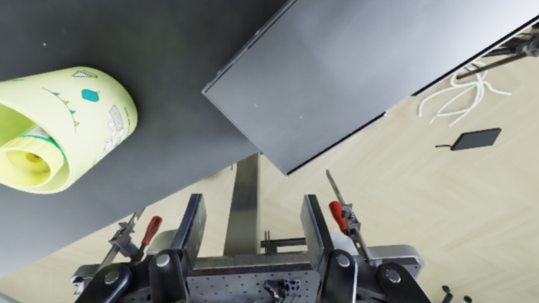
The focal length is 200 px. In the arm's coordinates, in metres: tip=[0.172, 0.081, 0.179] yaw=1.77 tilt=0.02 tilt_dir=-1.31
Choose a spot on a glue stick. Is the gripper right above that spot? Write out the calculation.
Glue stick: at (27, 168)
Going straight down, the gripper lands at: (256, 126)
Error right in the image ≈ -0.158 m
Error up in the image ≈ 0.016 m, ignoring height (the point only appears below the landing spot because of the viewpoint)
Image right, in the arm's axes = (cos(yaw), sin(yaw)) = (cos(1.77), sin(1.77)) = (-0.198, 0.980)
Image up, in the arm's axes = (-sin(yaw), cos(yaw)) = (-0.980, -0.198)
Move = error right × image right + error up × image up = -0.158 × (-0.198, 0.980) + 0.016 × (-0.980, -0.198) = (0.016, -0.158) m
New position = tip + move = (0.172, 0.081) + (0.016, -0.158) = (0.188, -0.077) m
Distance to move = √(0.016² + (-0.158)²) = 0.159 m
Lined up (within 0.02 m)? 0.159 ≥ 0.02, so no
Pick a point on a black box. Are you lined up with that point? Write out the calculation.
Black box: at (353, 133)
Going straight down, the gripper lands at: (256, 126)
Error right in the image ≈ 0.076 m
Error up in the image ≈ 0.029 m, ignoring height (the point only appears below the landing spot because of the viewpoint)
Image right, in the arm's axes = (cos(yaw), sin(yaw)) = (cos(1.77), sin(1.77)) = (-0.198, 0.980)
Image up, in the arm's axes = (-sin(yaw), cos(yaw)) = (-0.980, -0.198)
Move = error right × image right + error up × image up = 0.076 × (-0.198, 0.980) + 0.029 × (-0.980, -0.198) = (-0.043, 0.069) m
New position = tip + move = (0.172, 0.081) + (-0.043, 0.069) = (0.129, 0.150) m
Distance to move = √((-0.043)² + 0.069²) = 0.081 m
Lined up (within 0.02 m)? 0.081 ≥ 0.02, so no
